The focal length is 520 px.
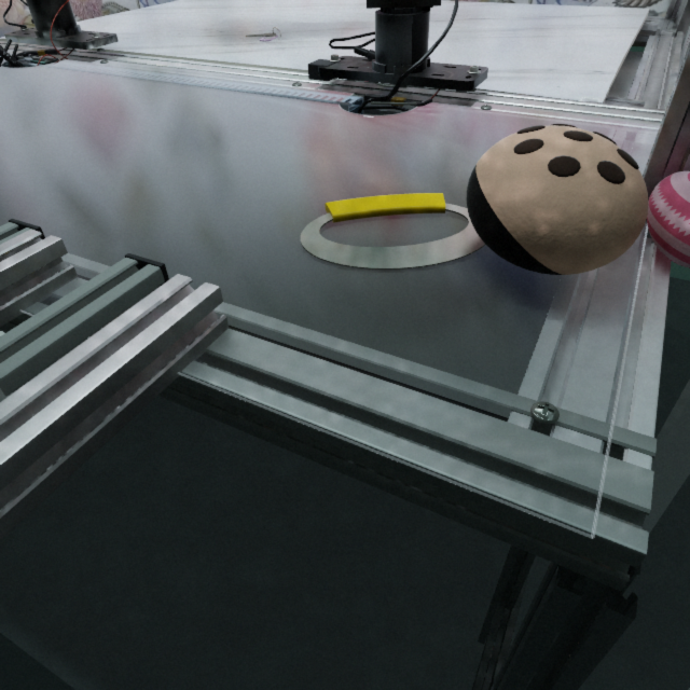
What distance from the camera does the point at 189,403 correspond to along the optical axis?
0.919ft

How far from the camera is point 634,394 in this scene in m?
0.247

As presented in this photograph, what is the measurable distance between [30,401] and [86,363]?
3.0 centimetres

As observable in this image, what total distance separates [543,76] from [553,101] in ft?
0.353

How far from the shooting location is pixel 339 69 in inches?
24.84

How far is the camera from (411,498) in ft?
0.767

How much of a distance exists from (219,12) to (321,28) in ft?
1.116

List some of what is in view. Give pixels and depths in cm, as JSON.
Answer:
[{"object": "spotted dome", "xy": [550, 204], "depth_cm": 27.1}]

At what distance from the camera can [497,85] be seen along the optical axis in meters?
0.654

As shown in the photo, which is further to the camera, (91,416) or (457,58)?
(457,58)

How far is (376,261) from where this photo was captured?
1.105 feet

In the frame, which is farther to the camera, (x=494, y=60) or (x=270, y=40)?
(x=270, y=40)

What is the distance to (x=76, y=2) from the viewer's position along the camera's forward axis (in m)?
1.179

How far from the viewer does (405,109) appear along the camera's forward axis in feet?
1.915

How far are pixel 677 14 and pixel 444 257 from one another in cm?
112.5

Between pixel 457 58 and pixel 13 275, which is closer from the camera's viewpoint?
pixel 13 275

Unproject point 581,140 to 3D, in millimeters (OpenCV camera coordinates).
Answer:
(133, -115, 291)

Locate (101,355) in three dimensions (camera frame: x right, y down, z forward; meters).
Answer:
(-0.114, 0.005, 0.243)
